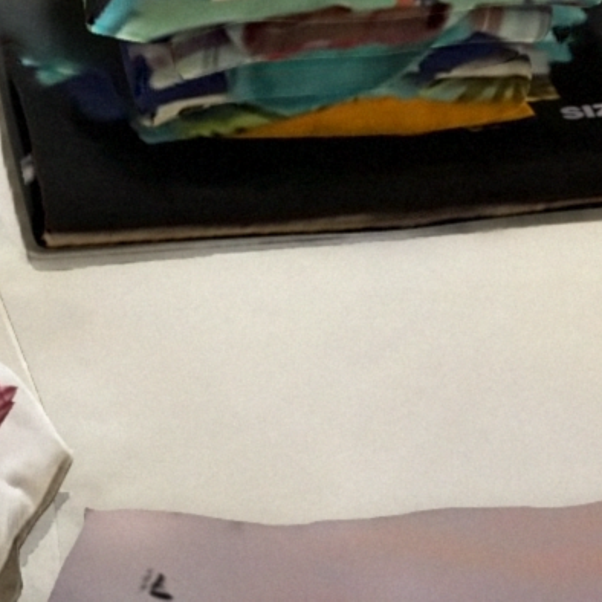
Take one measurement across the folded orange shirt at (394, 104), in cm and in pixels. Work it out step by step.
Real span ≈ 14.9 cm
Endpoints: (221, 137), (531, 78)
Span in the image = sqrt((531 - 221)^2 + (137 - 78)^2) = 316 px
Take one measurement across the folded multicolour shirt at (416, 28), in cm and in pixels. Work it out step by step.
Real span ≈ 17.8 cm
Endpoints: (171, 55), (552, 14)
Span in the image = sqrt((552 - 171)^2 + (55 - 14)^2) = 383 px
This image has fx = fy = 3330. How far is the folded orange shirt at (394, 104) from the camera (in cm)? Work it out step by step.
Depth = focal length * real span / span in the image = 3330 * 14.9 / 316 = 157.0 cm
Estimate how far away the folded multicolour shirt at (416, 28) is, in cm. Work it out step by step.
Depth = focal length * real span / span in the image = 3330 * 17.8 / 383 = 154.8 cm
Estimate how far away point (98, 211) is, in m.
1.501
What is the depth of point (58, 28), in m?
1.610
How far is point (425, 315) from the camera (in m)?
1.490
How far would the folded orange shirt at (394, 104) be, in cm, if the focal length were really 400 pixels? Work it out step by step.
Depth = focal length * real span / span in the image = 400 * 14.9 / 316 = 18.9 cm
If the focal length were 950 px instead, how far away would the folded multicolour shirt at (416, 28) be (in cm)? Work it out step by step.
Depth = focal length * real span / span in the image = 950 * 17.8 / 383 = 44.2 cm
